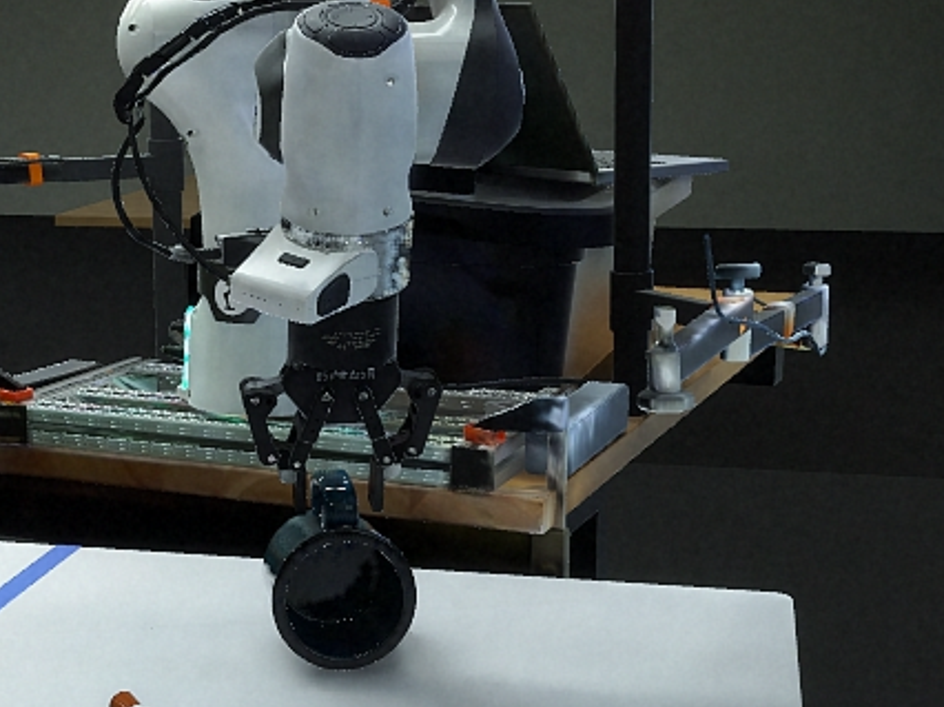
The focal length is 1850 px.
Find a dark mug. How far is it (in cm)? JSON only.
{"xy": [357, 617], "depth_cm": 139.2}
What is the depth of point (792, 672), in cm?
131.2
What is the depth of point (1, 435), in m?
1.785
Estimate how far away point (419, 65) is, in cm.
123.6
